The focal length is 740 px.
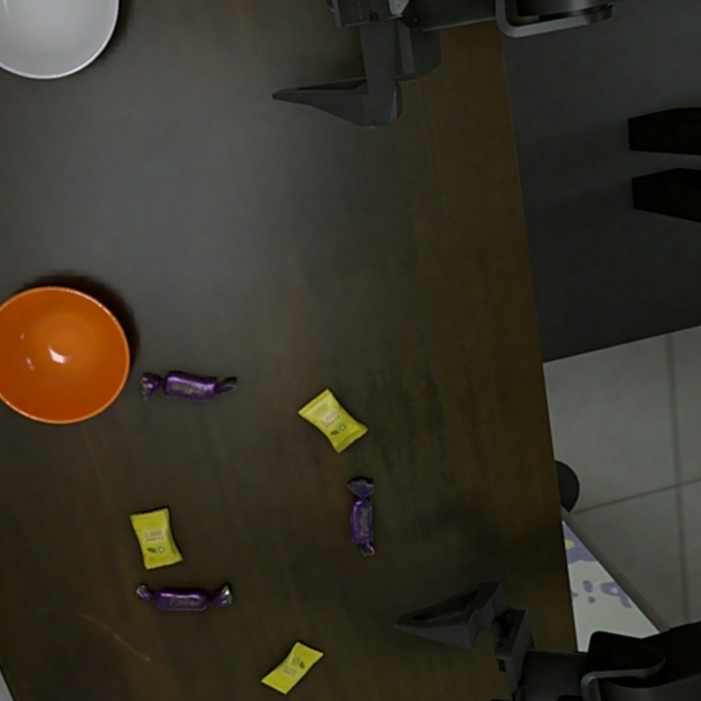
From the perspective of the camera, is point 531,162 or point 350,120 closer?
point 350,120

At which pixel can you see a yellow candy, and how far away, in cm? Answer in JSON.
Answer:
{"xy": [331, 423], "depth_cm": 70.5}

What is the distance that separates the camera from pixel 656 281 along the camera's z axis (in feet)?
4.23

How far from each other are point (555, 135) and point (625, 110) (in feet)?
0.39

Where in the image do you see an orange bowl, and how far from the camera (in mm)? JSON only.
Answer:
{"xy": [51, 379], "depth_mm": 647}

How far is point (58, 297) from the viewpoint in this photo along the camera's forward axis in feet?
2.04

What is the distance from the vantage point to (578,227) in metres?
1.24

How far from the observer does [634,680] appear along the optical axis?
20.97 inches

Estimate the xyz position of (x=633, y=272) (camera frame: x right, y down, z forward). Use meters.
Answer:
(0.474, -0.131, 1.278)

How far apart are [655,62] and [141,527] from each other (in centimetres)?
102.6

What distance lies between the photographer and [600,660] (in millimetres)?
547

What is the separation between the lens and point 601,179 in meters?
1.22

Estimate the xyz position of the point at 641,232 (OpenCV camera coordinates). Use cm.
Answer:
(48.0, -19.6, 125.9)

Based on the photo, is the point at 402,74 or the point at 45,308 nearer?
the point at 402,74

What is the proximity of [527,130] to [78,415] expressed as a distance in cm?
84.8

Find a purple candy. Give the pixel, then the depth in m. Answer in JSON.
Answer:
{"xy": [180, 597], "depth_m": 0.734}

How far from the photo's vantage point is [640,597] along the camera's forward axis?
128.6 cm

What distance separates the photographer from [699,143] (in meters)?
1.04

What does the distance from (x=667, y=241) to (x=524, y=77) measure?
372 millimetres

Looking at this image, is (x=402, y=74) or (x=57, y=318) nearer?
(x=402, y=74)
